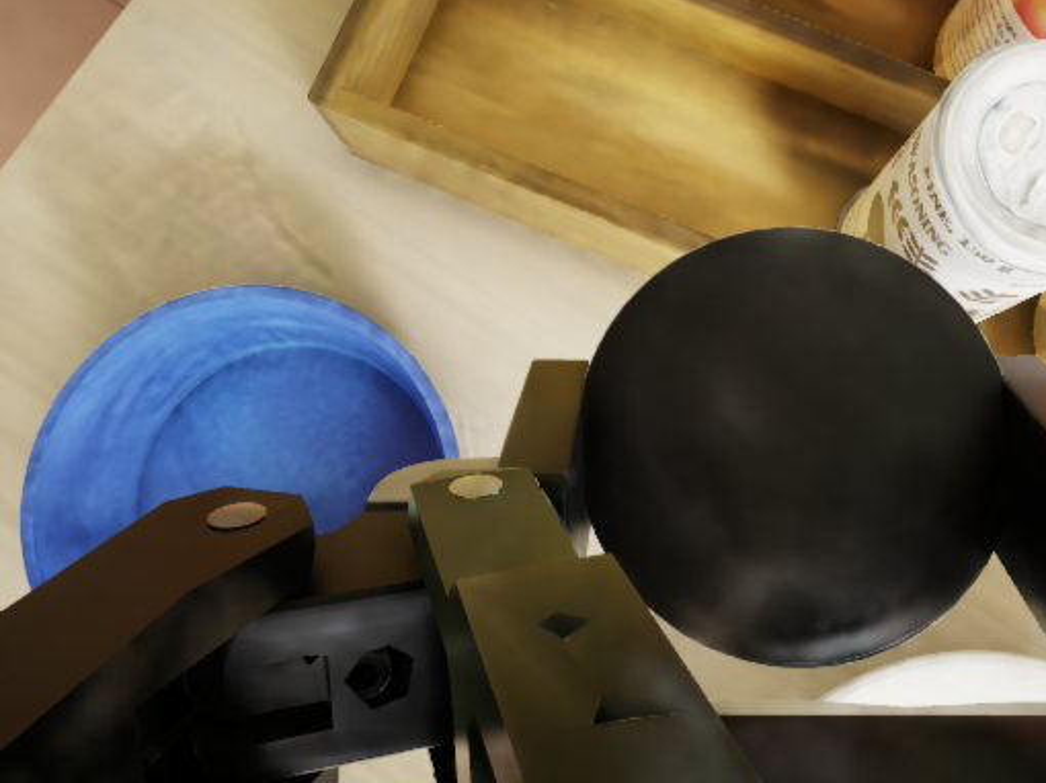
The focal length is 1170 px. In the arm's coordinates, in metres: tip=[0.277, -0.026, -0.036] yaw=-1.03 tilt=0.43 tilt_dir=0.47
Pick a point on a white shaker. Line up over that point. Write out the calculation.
White shaker: at (1010, 140)
Spot straight below the gripper: (762, 436)
Offset right in the image ≈ 0.059 m
Offset up in the image ≈ 0.063 m
Image right, in the arm's axes = (cos(yaw), sin(yaw)) = (cos(-1.03), sin(-1.03)) = (0.515, -0.857)
Image up, in the arm's axes = (-sin(yaw), cos(yaw)) = (0.857, 0.515)
Move = offset right · image right + offset up · image up = 0.059 · (0.515, -0.857) + 0.063 · (0.857, 0.515) = (0.084, -0.018) m
Goal = tip + move = (0.277, -0.026) + (0.084, -0.018) = (0.361, -0.044) m
Length of the move = √(0.084² + (-0.018)²) = 0.086 m
Lined up before the move (within 0.02 m)? 0.086 ≥ 0.02, so no
